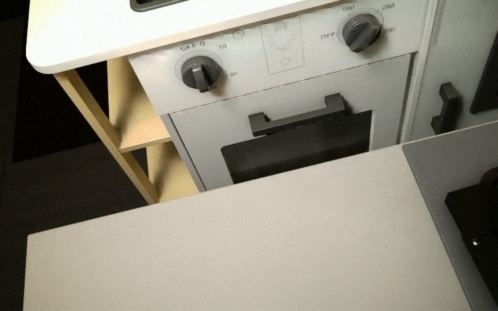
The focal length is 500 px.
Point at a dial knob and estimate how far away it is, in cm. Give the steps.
Location: (366, 29)
Opposite edges: (345, 42), (377, 20)
Apparent size = sqrt((377 - 345)^2 + (42 - 20)^2) = 39 px
True size ≈ 4.0 cm
Distance from the camera = focal length * true size / apparent size = 500 * 4.0 / 39 = 51.3 cm
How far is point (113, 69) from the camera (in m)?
0.74
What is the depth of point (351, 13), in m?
0.52
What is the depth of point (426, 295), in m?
0.44
